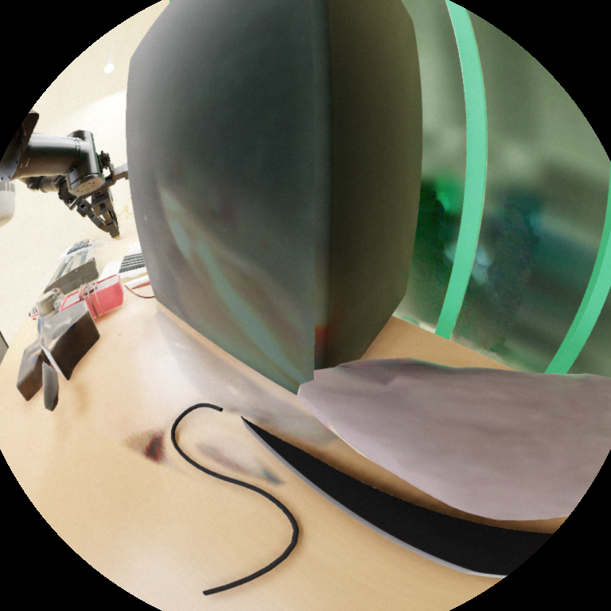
- larger camera distance the red multimeter located at (102,290) or the black curved strip located at (396,519): the red multimeter
- the green metal grille located at (480,148) range from camera: 168 mm
- the surface at (398,109) or the pale greyish-mauve sheet located at (400,426) in front: the pale greyish-mauve sheet located at (400,426)
- the red multimeter located at (102,290) distance from the pale greyish-mauve sheet located at (400,426): 435 mm
- less depth (the surface at (219,115) vs the surface at (367,433)): the surface at (367,433)
- the surface at (371,492) depth (from camera): 98 mm
- est. distance the green metal grille located at (480,148) to the black curved strip located at (396,519): 342 mm
